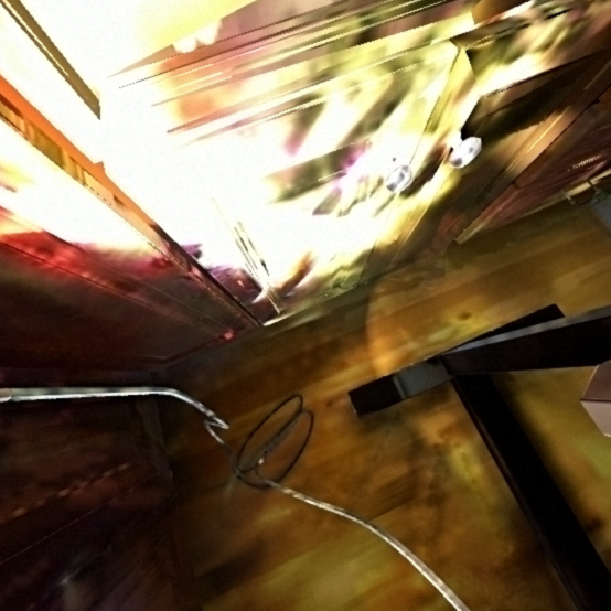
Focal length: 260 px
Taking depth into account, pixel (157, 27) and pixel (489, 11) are 21.6 cm apart.
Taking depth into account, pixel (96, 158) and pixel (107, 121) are 2.7 cm apart.
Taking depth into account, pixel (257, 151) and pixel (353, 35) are 9.3 cm apart.
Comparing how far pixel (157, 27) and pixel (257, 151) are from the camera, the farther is pixel (257, 151).
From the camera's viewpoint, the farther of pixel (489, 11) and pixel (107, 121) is pixel (489, 11).
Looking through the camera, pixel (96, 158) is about 15.5 cm away.
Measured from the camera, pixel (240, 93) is 15.3 cm away.
